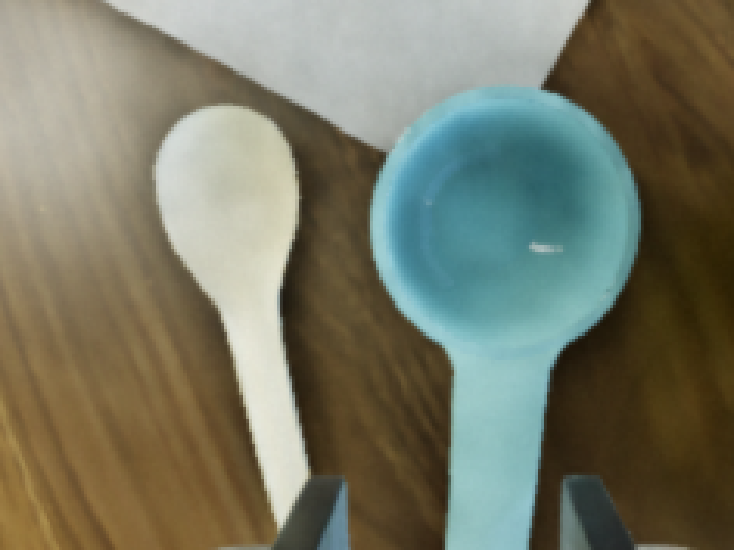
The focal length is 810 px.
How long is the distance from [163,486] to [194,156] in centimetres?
8.8

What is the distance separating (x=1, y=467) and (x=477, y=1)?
0.186 meters

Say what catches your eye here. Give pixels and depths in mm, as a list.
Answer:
- teal scoop (458, 191): 208 mm
- cream spoon (225, 191): 211 mm

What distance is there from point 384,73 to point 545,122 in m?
0.047

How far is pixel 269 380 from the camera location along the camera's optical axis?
0.201 metres

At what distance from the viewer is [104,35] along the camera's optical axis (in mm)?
214

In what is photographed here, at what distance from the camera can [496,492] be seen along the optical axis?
7.56 inches

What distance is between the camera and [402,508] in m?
0.213

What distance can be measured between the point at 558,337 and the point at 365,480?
0.067 metres

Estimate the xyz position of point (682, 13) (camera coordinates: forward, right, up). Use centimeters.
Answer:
(21.5, 9.0, 7.6)

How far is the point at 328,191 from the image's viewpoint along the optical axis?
0.214 m

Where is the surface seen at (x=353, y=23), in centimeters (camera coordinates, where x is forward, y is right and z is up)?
(21.2, -0.4, 6.8)

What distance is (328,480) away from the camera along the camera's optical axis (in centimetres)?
14.3

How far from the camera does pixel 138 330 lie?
0.698 feet

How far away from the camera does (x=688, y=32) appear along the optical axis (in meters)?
0.215
